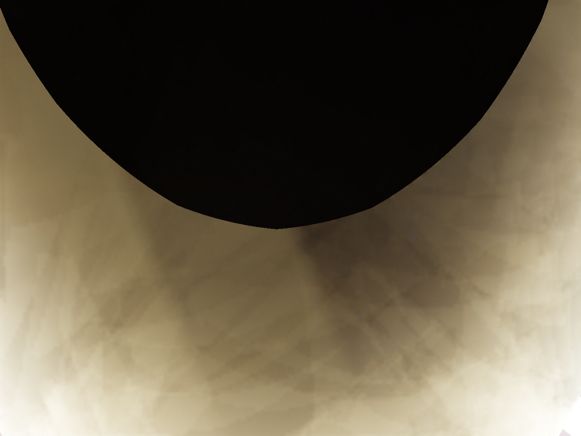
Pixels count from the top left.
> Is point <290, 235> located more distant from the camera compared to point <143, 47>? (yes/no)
No
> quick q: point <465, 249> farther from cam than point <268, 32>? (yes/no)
No
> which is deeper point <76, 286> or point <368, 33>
Point <368, 33>
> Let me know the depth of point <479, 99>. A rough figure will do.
0.07 m
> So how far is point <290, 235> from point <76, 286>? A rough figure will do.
0.01 m
